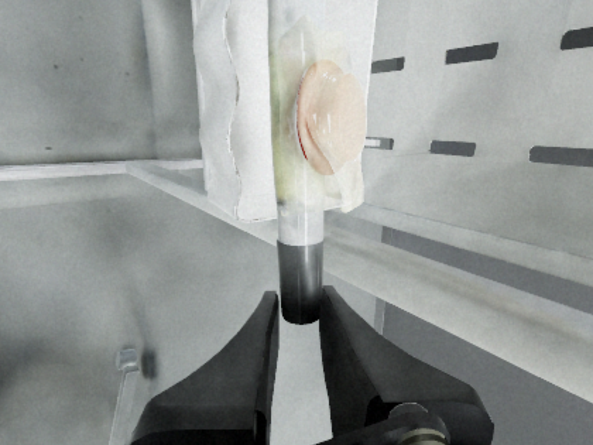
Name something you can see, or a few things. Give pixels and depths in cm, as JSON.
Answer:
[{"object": "black cylinder", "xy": [305, 301], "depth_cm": 10.1}, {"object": "marker", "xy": [308, 84], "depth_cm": 7.2}]

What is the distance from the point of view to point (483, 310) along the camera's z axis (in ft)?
0.419

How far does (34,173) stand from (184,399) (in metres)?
0.576

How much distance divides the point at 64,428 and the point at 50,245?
17.37 inches

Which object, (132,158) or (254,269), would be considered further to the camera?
(254,269)

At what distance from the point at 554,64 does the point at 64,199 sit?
72.1cm

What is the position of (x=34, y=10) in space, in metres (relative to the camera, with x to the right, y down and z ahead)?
(-0.426, -0.342, 0.515)

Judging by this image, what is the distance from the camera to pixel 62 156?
575 millimetres

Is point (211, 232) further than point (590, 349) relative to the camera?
Yes

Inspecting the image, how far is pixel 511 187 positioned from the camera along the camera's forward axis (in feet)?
0.429

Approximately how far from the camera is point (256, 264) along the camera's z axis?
3.076 ft

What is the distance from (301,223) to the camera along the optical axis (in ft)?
0.310

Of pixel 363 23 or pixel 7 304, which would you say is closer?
pixel 363 23

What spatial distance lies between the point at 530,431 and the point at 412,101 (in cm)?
147.1

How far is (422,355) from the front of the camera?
1355mm

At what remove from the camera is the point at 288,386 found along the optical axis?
1.189 metres

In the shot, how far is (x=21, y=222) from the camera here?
556 mm

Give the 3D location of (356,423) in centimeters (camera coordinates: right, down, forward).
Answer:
(1.2, 4.2, 6.1)
